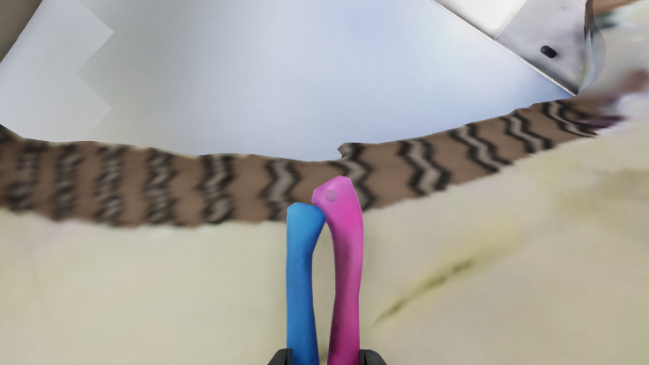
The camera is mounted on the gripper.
Between the surface at (522,223) and the pink blue thread snips near (346,231), the more distant from the lens is the surface at (522,223).
Subtracting the depth of the surface at (356,342) from that of the surface at (324,306) gives 3.4 cm.
The surface at (593,156) is at a depth of 13.3 cm.
